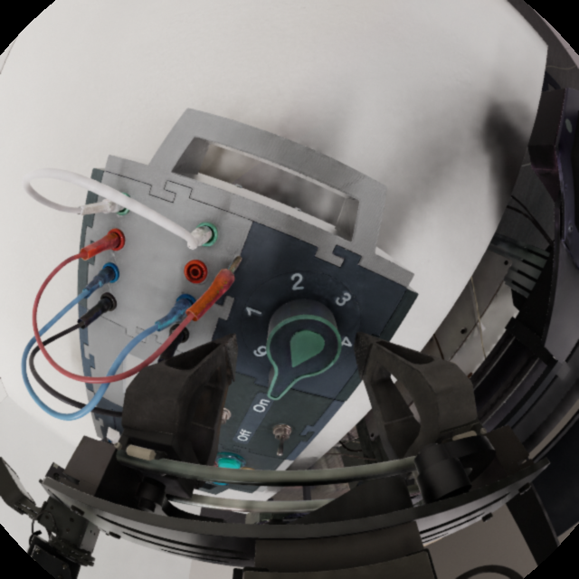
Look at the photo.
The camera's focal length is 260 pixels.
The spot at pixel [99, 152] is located 0.26 meters from the end effector's fingertips.
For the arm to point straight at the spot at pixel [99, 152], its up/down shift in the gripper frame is 0.14 meters up.
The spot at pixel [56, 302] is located 0.33 meters from the end effector's fingertips.
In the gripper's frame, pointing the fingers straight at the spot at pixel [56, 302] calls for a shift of 0.31 meters left and 0.02 meters down.
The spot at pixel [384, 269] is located 0.07 meters from the end effector's fingertips.
